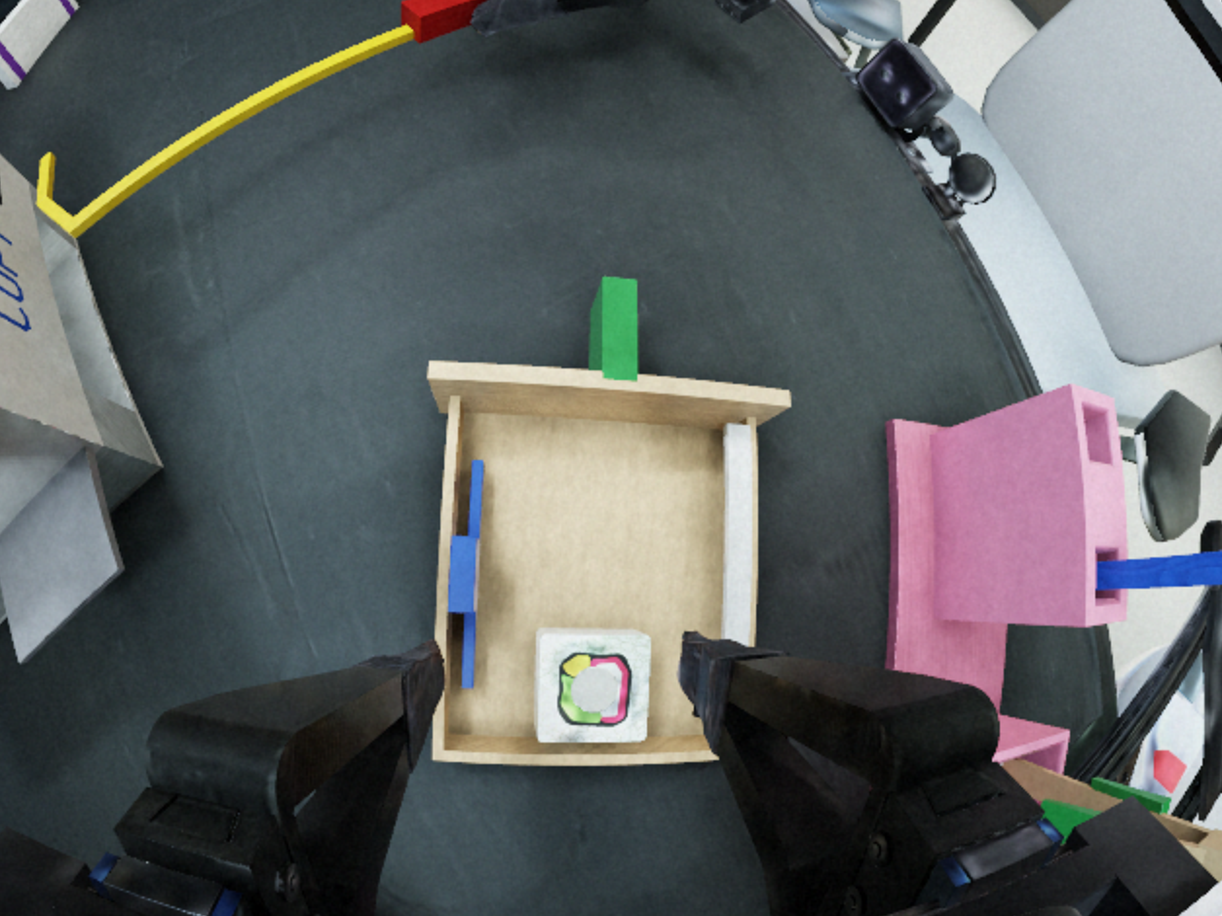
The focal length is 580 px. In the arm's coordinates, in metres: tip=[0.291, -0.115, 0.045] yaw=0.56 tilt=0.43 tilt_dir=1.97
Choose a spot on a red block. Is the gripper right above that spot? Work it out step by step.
Red block: pixel (443, 8)
Spot straight below the gripper: (540, 626)
Offset right in the image ~ -0.044 m
Offset up in the image ~ 0.232 m
Image right, in the arm's axes = (cos(yaw), sin(yaw)) = (cos(0.56), sin(0.56)) = (0.847, 0.531)
Image up, in the arm's axes = (-sin(yaw), cos(yaw)) = (-0.531, 0.847)
Move = offset right * image right + offset up * image up = -0.044 * (0.847, 0.531) + 0.232 * (-0.531, 0.847) = (-0.160, 0.173) m
New position = tip + move = (0.291, -0.115) + (-0.160, 0.173) = (0.131, 0.058) m
Length of the move = sqrt((-0.160)**2 + 0.173**2) = 0.236 m
Lined up (within 0.02 m)? 0.236 >= 0.02, so no
